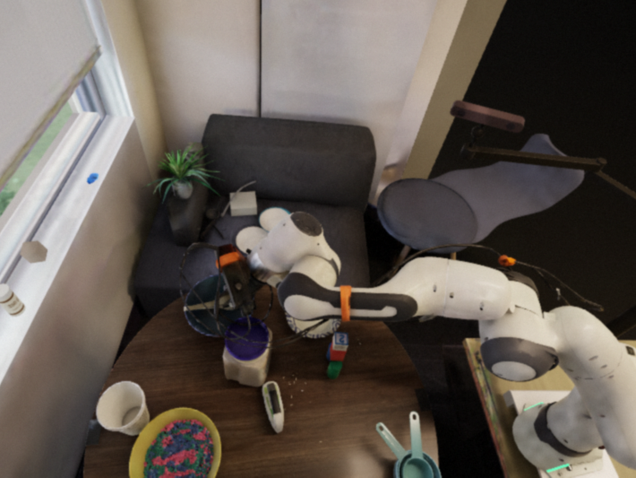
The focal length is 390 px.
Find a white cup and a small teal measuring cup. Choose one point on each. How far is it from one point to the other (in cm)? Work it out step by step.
White cup: pixel (126, 403), depth ~ 85.5 cm
Small teal measuring cup: pixel (411, 465), depth ~ 81.3 cm
Gap across the image ~ 62.0 cm
Depth gap = 85.5 - 81.3 = 4.2 cm
Total distance = sqrt(gap across the image**2 + depth gap**2) = sqrt(62.0**2 + 4.2**2) = 62.1 cm
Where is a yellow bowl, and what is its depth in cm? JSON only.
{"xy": [156, 427], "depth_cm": 81.8}
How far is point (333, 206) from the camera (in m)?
2.194
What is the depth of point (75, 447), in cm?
154.2
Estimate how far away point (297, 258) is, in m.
0.817
